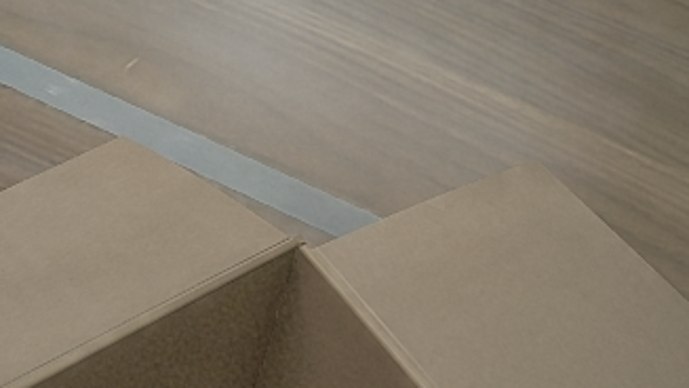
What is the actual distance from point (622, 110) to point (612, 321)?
0.703ft

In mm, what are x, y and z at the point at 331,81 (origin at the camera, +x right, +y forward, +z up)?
(-7, 433, 50)

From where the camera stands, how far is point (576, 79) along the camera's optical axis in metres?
0.460

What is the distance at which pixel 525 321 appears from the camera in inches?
9.62

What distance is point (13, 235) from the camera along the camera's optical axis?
0.840 ft

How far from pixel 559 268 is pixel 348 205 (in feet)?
0.472

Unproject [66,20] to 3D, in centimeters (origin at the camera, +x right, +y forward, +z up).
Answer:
(-12.7, 42.4, 7.9)

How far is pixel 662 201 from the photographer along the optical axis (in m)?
0.430

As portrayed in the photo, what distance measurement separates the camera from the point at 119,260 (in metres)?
0.234

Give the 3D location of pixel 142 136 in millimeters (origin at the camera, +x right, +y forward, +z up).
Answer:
(-86, 398, 25)

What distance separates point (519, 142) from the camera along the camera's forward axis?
17.06 inches

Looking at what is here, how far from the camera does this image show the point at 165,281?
0.222 m

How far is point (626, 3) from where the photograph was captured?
494 millimetres

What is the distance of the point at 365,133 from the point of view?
0.420m
